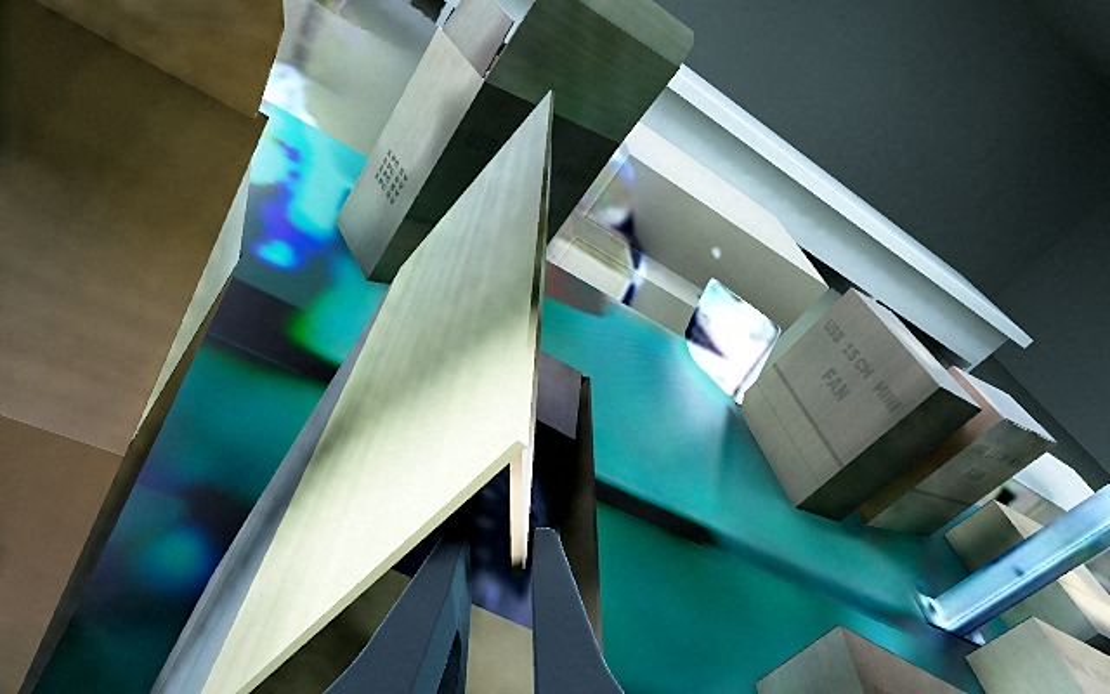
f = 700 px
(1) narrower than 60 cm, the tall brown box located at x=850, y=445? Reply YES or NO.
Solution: YES.
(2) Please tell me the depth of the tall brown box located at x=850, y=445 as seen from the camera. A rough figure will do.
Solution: Roughly 85 cm.
